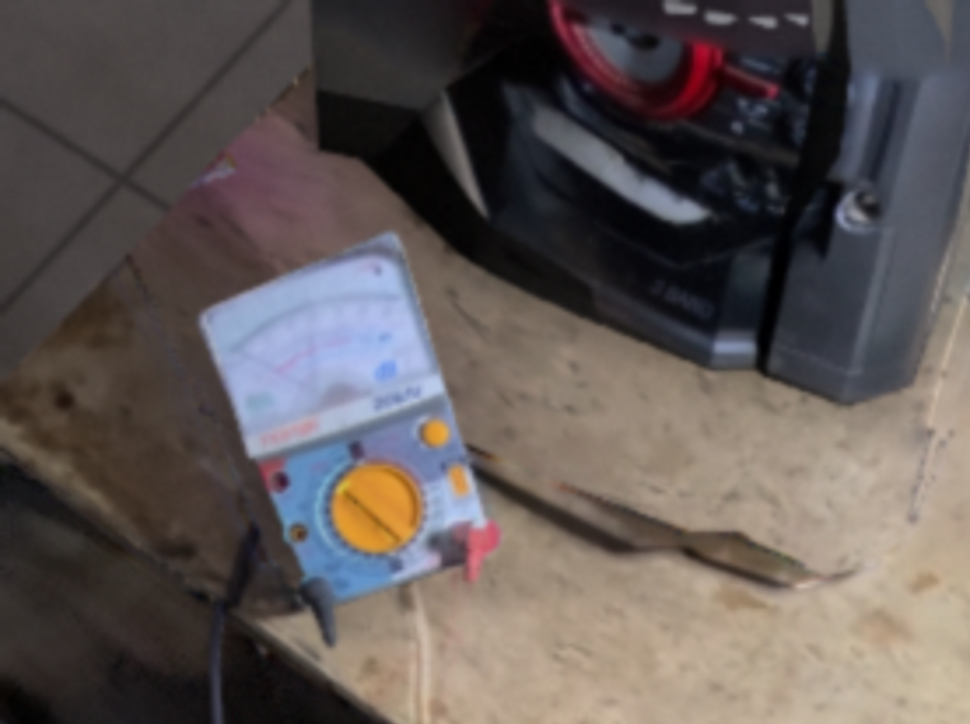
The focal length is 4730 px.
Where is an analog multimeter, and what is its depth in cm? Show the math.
Location: (400, 494)
Edge pixels: (294, 270), (413, 580)
Apparent size = √((413 - 294)² + (580 - 270)²) = 332 px
Real size ≈ 13.9 cm
Depth = focal length · real size / apparent size = 4730 · 13.9 / 332 = 198.0 cm
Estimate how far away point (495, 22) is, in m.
1.969
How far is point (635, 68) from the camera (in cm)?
193.4
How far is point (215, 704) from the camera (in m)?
2.025
